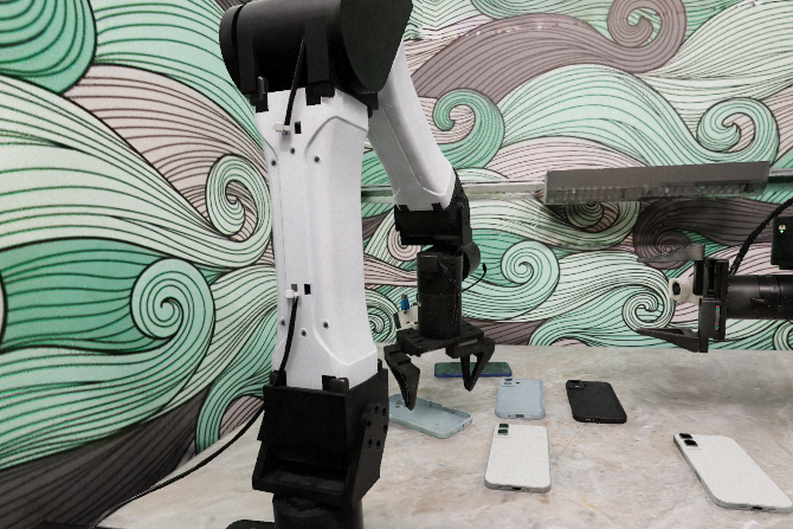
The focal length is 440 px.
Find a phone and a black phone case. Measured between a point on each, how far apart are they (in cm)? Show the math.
Phone: pixel (723, 457), depth ≈ 50.5 cm
Black phone case: pixel (601, 393), depth ≈ 69.9 cm
Gap in the image plane ≈ 8.1 cm
Depth gap = 69.9 - 50.5 = 19.4 cm
Total distance = √(gap in the image plane² + depth gap²) = √(8.1² + 19.4²) = 21.0 cm
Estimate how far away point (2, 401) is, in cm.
39.7
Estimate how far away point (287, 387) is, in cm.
30.2
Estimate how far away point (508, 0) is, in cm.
95.9
